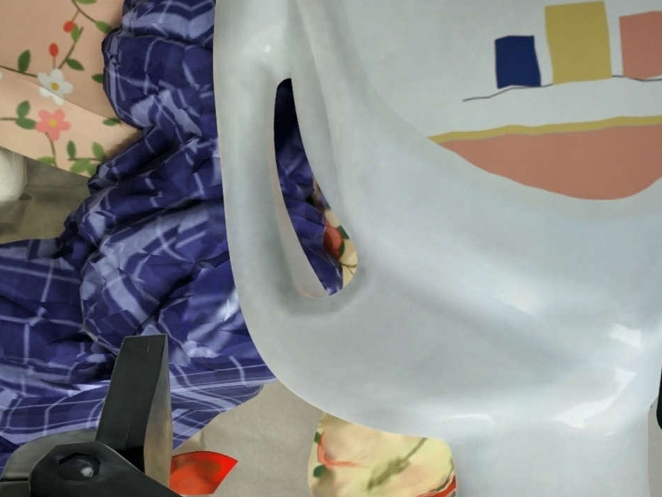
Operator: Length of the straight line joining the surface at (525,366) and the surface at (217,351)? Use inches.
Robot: About 6.7 in.
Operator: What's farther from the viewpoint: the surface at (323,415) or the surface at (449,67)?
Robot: The surface at (323,415).
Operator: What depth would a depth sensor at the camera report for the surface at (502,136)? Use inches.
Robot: About 10.5 in.
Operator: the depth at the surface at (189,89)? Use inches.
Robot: About 15.7 in.
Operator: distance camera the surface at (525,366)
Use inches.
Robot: About 10.5 in.
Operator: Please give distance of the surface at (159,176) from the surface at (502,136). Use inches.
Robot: About 7.5 in.
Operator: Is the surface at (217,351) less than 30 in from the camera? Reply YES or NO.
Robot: YES.
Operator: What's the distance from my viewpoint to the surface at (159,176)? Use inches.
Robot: About 16.2 in.
